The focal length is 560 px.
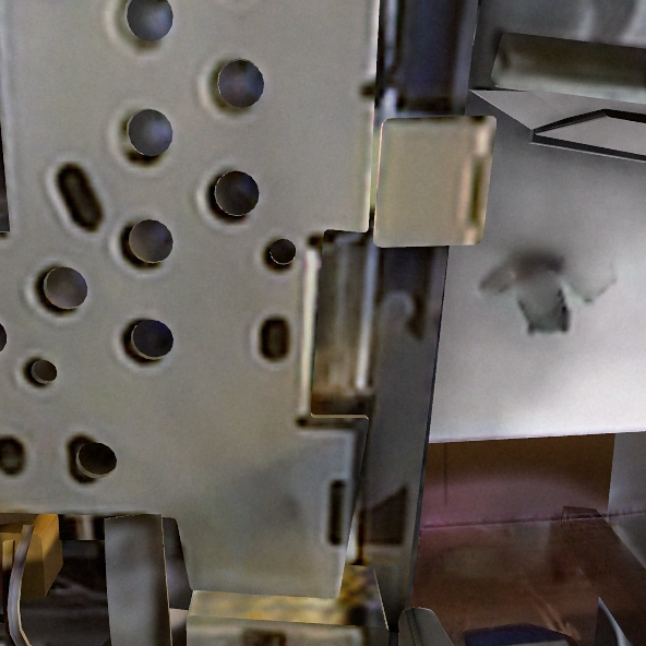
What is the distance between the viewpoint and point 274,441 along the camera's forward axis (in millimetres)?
75

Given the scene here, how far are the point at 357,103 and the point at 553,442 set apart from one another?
84.7 centimetres

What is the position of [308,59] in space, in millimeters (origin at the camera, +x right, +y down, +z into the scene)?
(-2, -30, 63)

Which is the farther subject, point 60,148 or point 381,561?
point 381,561

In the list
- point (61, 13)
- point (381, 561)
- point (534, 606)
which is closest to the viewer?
point (61, 13)

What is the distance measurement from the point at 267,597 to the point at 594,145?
0.097m

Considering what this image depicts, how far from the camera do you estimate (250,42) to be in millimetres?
63

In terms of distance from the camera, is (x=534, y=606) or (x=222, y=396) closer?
(x=222, y=396)

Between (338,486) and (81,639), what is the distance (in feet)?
0.206

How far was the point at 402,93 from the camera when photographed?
0.073 meters

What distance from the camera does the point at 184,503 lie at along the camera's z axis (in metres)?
0.076

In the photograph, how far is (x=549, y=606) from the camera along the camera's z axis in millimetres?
879

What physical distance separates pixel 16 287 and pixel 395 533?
65mm

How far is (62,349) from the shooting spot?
0.070 metres

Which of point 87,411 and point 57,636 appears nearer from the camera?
point 87,411

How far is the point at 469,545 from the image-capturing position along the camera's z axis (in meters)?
0.857

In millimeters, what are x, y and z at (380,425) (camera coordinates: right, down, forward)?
(9, 15, 84)

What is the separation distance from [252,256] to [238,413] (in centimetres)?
2.1

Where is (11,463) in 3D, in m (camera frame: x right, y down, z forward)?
(-0.041, 0.018, 0.073)

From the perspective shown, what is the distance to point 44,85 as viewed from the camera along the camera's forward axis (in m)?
0.063

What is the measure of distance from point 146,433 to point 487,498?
0.848m

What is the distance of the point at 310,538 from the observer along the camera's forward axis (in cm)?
7.9

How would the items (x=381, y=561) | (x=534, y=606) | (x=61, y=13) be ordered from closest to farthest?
(x=61, y=13) < (x=381, y=561) < (x=534, y=606)
